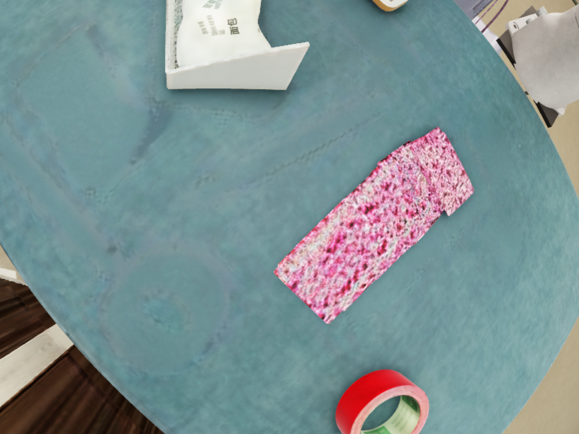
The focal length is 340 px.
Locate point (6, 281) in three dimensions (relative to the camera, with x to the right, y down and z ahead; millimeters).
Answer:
(-787, 208, 699)

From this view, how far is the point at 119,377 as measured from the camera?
11.88 inches

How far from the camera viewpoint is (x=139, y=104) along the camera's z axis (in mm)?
311

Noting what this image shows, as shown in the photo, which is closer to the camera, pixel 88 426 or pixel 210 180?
pixel 210 180

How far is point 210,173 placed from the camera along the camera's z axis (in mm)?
327

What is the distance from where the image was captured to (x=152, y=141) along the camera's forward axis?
314 millimetres

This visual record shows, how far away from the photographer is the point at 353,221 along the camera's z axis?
0.357m

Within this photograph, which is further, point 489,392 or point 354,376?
point 489,392

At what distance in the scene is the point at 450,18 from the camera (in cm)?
40.8

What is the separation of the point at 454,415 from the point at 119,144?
22.19 inches

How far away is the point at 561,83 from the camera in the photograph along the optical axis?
38.2 cm

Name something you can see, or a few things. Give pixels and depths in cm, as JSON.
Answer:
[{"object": "pink mottled strip", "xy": [417, 177], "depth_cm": 37.2}, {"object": "pink speckled strip", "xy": [337, 229], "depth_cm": 35.3}, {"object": "red tape roll", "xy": [412, 406], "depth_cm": 34.5}]

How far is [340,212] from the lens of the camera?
354mm

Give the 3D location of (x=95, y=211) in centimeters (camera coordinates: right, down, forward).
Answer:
(-19.5, -0.3, 30.0)

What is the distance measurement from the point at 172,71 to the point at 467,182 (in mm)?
362

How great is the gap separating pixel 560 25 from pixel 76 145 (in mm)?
675

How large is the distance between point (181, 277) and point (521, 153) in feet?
1.644

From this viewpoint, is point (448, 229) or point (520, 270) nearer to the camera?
point (448, 229)
